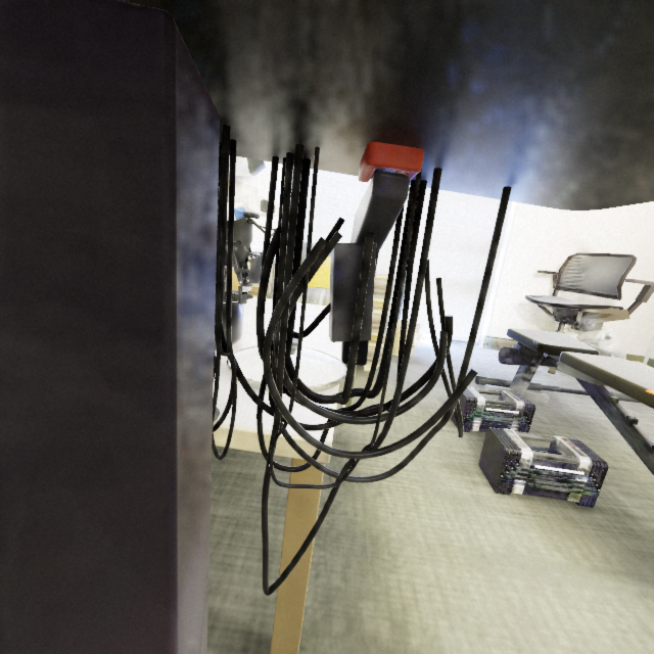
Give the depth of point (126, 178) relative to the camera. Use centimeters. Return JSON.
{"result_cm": 7.9}

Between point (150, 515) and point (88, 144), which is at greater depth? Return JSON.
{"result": "point (150, 515)"}

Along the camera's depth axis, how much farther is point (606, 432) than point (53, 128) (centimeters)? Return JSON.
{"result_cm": 142.1}

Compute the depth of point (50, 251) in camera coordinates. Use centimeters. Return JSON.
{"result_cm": 8.1}

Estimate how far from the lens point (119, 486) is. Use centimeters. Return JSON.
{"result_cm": 9.8}

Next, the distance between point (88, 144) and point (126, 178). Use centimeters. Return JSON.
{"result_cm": 1.1}

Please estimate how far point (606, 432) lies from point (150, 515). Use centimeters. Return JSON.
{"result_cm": 203.7}

